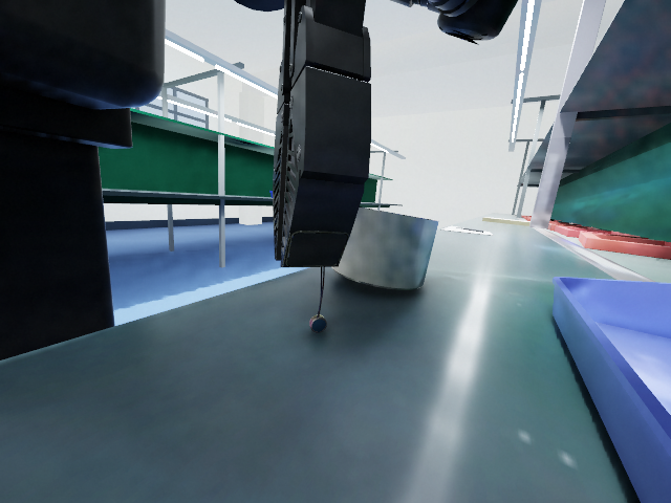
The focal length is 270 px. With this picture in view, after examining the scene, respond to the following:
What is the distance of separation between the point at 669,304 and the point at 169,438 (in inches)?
10.97

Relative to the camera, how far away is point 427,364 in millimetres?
127

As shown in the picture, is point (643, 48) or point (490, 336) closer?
point (490, 336)

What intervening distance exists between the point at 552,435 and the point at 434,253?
342 mm

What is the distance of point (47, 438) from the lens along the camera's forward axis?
0.077 meters

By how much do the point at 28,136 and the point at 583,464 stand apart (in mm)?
527

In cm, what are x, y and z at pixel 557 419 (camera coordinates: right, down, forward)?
(8.3, 6.3, 10.0)

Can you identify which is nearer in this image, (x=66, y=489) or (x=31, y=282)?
(x=66, y=489)

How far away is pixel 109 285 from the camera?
15.84 inches

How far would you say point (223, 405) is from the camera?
94mm

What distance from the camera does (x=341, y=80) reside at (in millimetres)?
92

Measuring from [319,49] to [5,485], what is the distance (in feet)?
0.485

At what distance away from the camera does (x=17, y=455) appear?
0.236 ft

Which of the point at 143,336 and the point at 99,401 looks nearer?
the point at 99,401

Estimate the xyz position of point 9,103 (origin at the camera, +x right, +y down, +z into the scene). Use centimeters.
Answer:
(-32.1, -14.6, 26.2)

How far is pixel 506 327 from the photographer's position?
0.174 metres

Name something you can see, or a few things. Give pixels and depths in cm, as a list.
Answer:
- small wired component (318, 325): 14.6 cm

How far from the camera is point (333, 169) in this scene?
9.2cm
